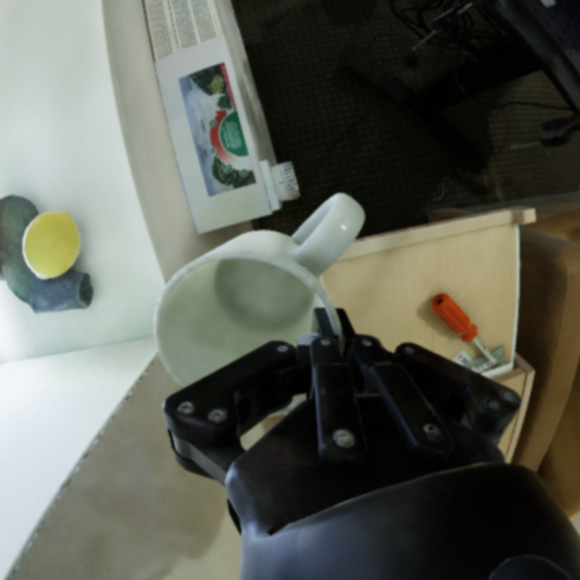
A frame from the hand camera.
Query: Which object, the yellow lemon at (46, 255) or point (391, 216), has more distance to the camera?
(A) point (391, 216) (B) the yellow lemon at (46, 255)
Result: A
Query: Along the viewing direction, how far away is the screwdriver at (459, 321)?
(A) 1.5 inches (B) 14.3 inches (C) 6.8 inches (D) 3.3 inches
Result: B
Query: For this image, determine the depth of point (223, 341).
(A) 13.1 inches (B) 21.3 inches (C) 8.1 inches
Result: C
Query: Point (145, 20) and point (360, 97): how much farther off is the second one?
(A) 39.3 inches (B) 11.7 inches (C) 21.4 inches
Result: C
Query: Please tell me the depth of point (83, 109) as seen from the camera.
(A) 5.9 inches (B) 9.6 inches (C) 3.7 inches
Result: B
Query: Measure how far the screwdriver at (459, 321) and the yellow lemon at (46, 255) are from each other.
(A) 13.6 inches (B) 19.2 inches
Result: B
